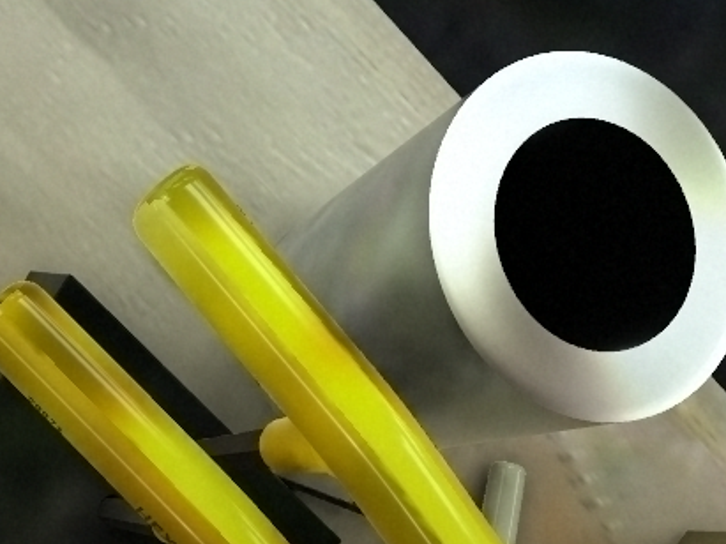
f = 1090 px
The distance from the camera to the hollow cylinder at (599,295) comes out to 34.7cm.
Of the pair the point at (320,502) and the point at (495,50), the one farther out is the point at (495,50).
The actual distance between the point at (253,484) and the hollow cylinder at (599,295) is close to 12.7cm.
The estimated depth of the point at (566,279) from the camera is 36.5cm.
Along the camera's viewing axis, the point at (253,484) is 35.8cm out.
